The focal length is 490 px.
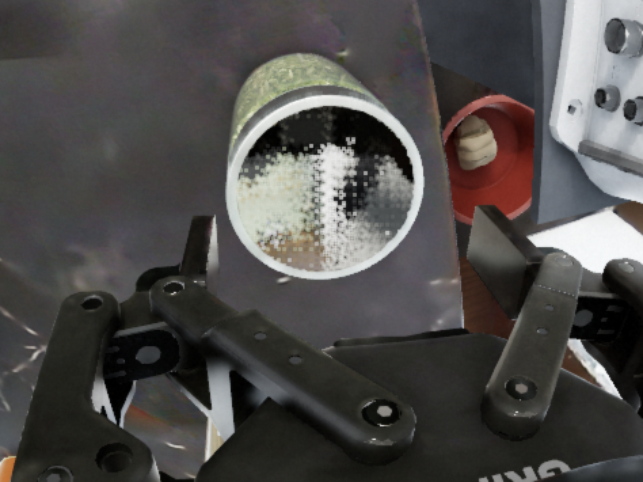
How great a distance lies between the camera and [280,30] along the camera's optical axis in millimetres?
262

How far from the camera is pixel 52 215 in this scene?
29.7 centimetres

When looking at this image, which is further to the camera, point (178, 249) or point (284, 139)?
point (178, 249)

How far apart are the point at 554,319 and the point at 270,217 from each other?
121 mm

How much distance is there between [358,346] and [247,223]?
10.3cm

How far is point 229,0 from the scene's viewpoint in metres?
0.250

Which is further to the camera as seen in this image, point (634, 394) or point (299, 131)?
point (299, 131)

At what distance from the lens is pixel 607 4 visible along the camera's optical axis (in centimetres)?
25.9

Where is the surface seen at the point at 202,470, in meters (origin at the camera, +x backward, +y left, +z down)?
(-0.072, 0.018, 0.037)

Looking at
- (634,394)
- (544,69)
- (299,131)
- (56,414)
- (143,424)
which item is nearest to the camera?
(56,414)

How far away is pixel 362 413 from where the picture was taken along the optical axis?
0.075 meters

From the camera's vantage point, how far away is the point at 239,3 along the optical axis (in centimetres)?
25.1

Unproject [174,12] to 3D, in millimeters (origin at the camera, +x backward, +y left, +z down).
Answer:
(-248, 82, -128)

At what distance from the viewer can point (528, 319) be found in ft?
0.310

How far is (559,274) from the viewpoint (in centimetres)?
11.6

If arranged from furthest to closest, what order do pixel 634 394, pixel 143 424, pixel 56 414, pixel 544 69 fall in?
pixel 143 424 > pixel 544 69 > pixel 634 394 > pixel 56 414

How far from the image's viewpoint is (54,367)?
3.23 inches

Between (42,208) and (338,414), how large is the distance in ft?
0.962

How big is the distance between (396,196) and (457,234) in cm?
102.6

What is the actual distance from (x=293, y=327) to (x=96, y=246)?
0.154m

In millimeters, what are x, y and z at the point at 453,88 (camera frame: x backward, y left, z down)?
(-995, -287, -316)

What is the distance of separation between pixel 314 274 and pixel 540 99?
0.694 ft
